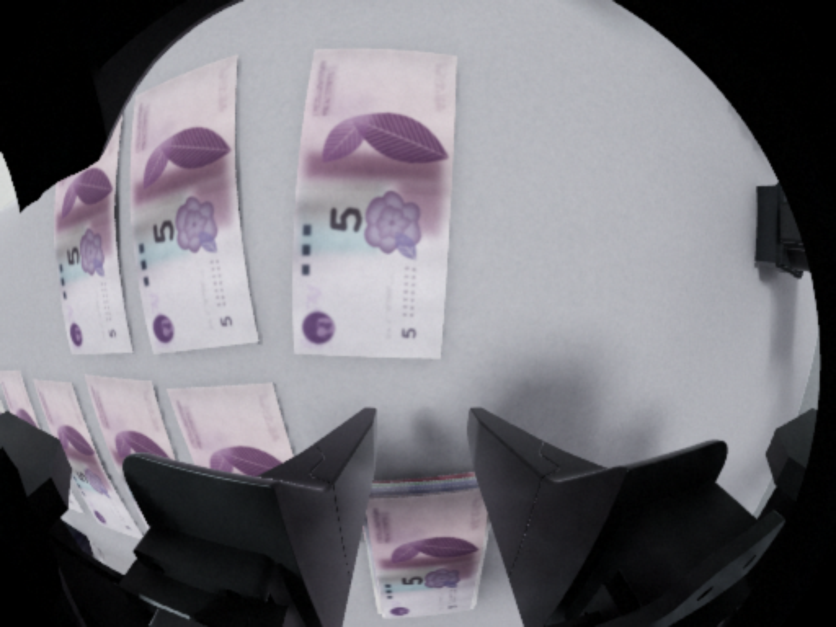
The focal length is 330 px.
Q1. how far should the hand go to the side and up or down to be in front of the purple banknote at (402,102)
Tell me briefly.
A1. Go 0.6cm to the left and 12.0cm up.

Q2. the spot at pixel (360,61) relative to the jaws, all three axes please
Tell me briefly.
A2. You'd move 2.5cm to the left, 14.2cm up and 3.4cm forward.

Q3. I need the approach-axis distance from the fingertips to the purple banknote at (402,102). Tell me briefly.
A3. Around 3.5cm forward.

